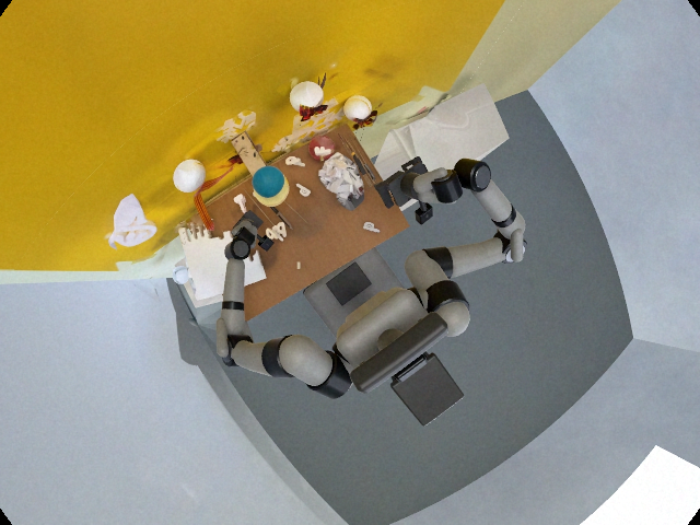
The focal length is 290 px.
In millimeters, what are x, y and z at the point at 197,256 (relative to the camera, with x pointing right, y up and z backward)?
(-596, 23, -1047)

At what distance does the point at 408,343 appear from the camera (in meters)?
0.44

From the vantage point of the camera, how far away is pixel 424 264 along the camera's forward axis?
2.221 feet

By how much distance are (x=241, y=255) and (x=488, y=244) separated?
670 millimetres

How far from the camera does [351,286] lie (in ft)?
5.12

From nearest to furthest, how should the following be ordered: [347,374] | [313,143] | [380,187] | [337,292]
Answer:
[347,374] < [380,187] < [313,143] < [337,292]

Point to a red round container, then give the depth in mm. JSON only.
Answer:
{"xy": [326, 140], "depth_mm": 1062}

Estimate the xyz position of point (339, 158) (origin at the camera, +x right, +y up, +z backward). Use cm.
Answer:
(-4.0, 39.9, -107.8)

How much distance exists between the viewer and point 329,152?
1045 millimetres

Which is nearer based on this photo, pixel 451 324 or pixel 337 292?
pixel 451 324

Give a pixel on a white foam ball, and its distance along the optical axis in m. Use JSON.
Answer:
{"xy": [358, 108], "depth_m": 0.920}

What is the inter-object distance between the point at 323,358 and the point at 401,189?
39.9 cm

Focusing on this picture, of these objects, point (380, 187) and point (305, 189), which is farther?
point (305, 189)

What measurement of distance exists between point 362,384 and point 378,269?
116.0 centimetres

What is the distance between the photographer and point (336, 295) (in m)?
1.55

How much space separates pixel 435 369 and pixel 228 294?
558 mm

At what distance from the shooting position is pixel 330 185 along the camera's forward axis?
107.4cm

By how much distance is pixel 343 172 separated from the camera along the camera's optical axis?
106.1 centimetres

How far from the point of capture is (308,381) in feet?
1.82
